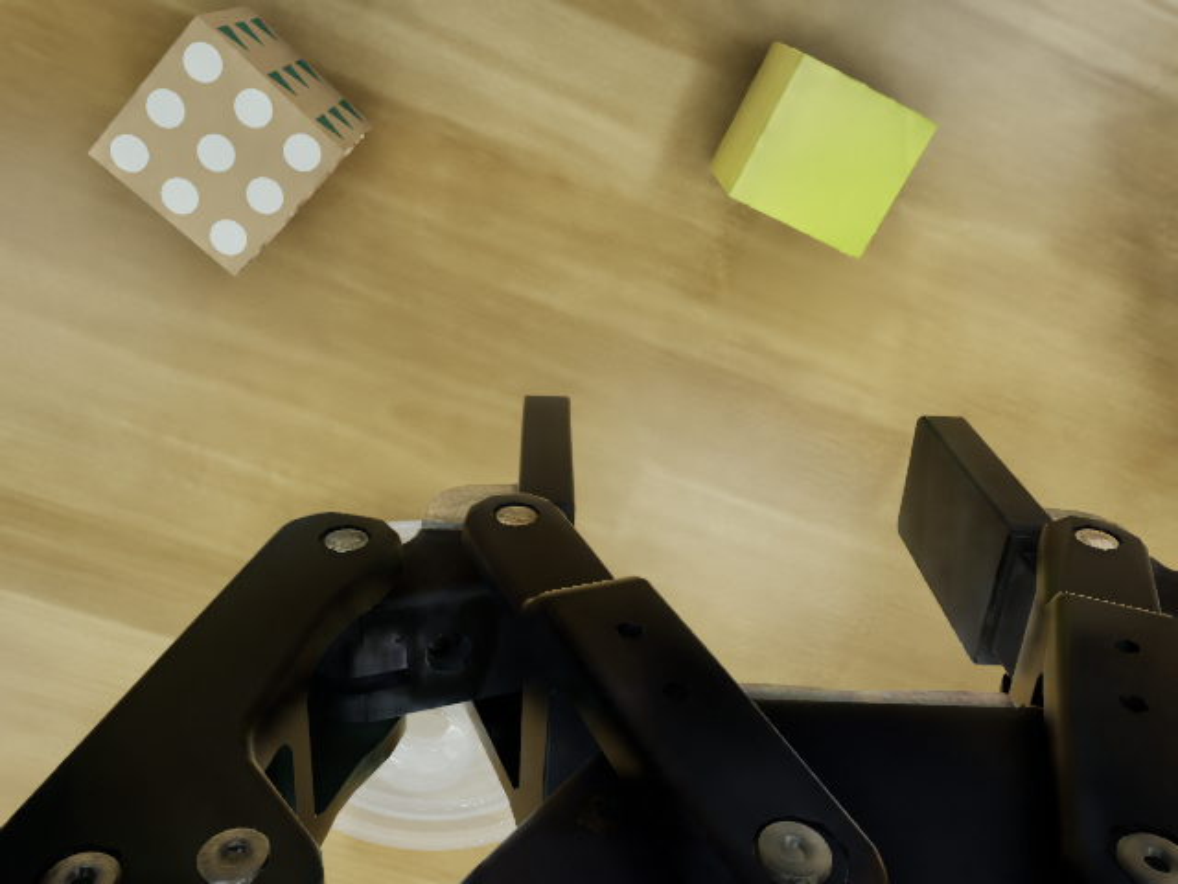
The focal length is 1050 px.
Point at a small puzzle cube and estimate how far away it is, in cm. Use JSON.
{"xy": [262, 115], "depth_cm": 16.7}
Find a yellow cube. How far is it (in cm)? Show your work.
Position in the image: (851, 142)
Edge pixels: (782, 222), (857, 81)
Size in the image = sqrt((857 - 782)^2 + (222 - 81)^2) = 160 px
Physical size: about 2.5 cm
Distance = focal length * physical size / size in the image = 1050 * 2.5 / 160 = 16.4 cm
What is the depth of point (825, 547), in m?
0.24
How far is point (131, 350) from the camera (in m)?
0.21
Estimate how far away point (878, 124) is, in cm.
17.4
